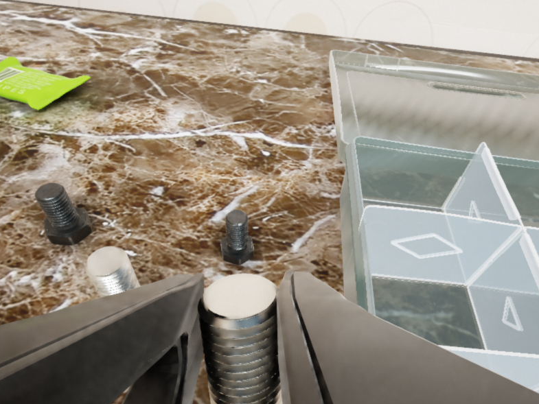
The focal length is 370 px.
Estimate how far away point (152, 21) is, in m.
0.404
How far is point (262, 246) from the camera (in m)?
0.219
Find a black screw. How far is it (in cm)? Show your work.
Position in the image: (66, 226)
Opposite edges: (55, 183), (72, 245)
Size in the image = √((72 - 55)² + (245 - 183)²) = 64 px
Real size ≈ 3.6 cm
Distance = focal length · real size / size in the image = 370 · 3.6 / 64 = 20.8 cm
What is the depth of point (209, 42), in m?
0.384
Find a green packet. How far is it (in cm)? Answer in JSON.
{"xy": [33, 86], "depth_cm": 28.3}
